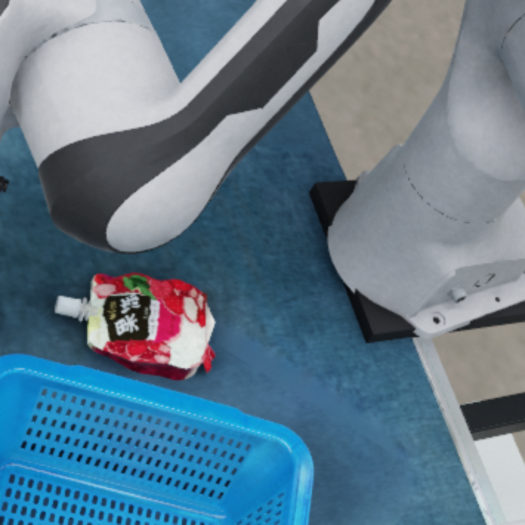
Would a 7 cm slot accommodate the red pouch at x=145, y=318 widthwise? No.
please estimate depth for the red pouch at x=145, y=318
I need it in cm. 114.6 cm.
